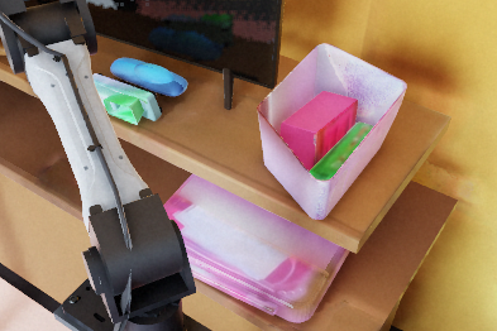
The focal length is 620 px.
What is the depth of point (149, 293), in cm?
56.6
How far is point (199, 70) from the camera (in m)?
0.999
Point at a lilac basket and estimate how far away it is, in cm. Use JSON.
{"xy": [318, 196], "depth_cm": 71.9}
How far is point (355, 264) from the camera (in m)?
0.905
